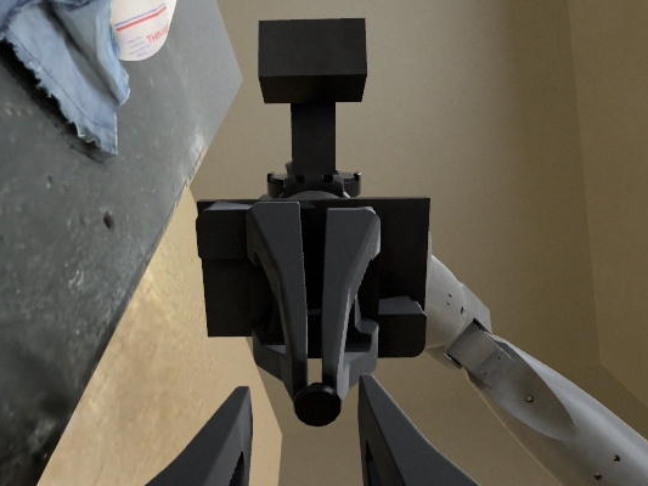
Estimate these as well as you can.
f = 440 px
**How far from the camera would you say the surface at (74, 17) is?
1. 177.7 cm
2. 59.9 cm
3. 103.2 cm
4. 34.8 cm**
4. 34.8 cm

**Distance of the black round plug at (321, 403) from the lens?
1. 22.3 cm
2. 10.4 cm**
2. 10.4 cm

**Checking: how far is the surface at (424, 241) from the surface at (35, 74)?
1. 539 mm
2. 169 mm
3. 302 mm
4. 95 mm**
3. 302 mm

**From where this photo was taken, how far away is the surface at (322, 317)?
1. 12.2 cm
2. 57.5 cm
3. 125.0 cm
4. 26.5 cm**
1. 12.2 cm

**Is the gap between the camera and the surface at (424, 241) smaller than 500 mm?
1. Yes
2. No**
1. Yes

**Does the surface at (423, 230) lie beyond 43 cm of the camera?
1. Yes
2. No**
2. No

